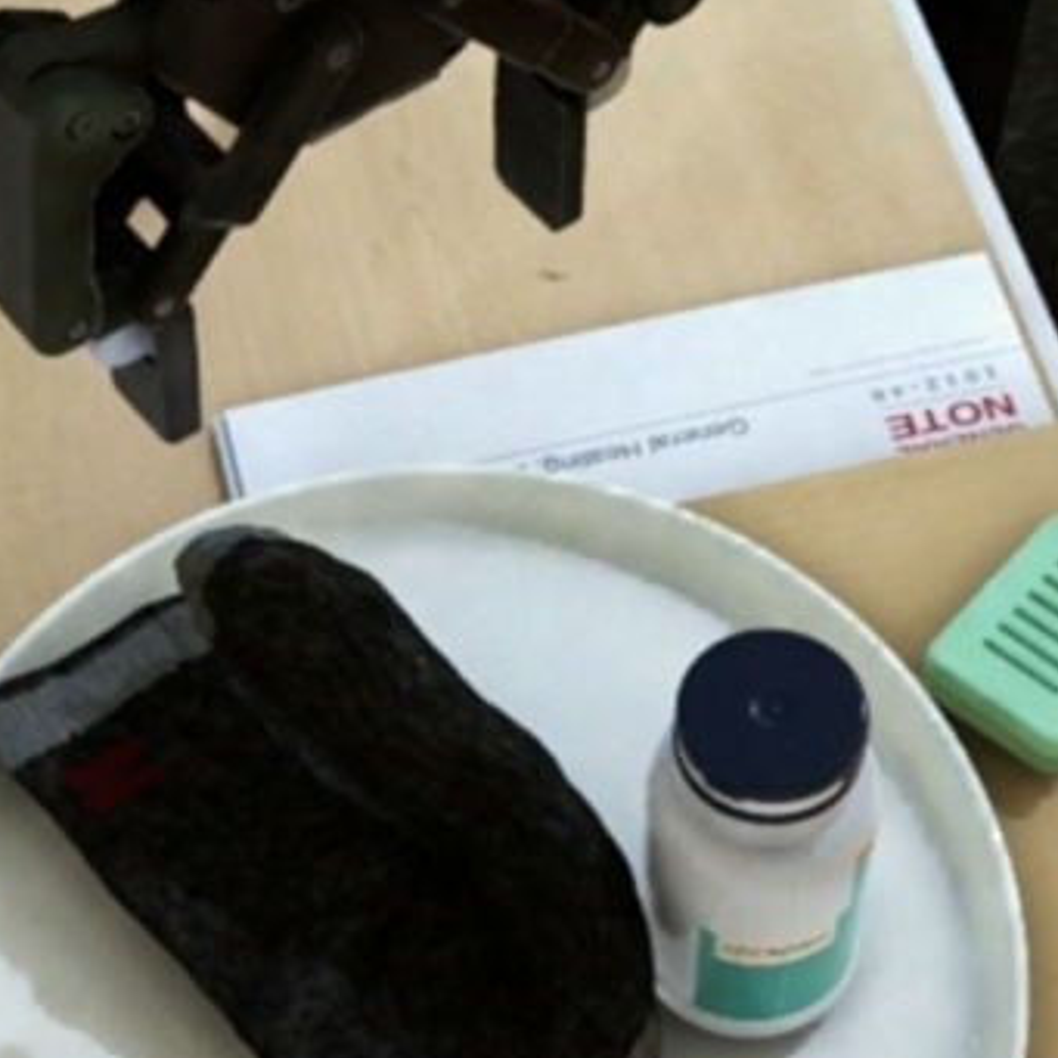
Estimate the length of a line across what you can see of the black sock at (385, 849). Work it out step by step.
Physical size ≈ 9.4 cm
Endpoints: (211, 1001), (524, 729)
Size in the image = √((524 - 211)² + (1001 - 729)²) = 415 px
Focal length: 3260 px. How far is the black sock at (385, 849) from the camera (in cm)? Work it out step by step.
Depth = focal length · physical size / size in the image = 3260 · 9.4 / 415 = 73.8 cm
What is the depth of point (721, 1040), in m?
0.741
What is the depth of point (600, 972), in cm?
69.6
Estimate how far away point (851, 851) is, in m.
0.678
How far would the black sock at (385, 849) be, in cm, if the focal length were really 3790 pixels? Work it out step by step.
Depth = focal length · physical size / size in the image = 3790 · 9.4 / 415 = 85.8 cm
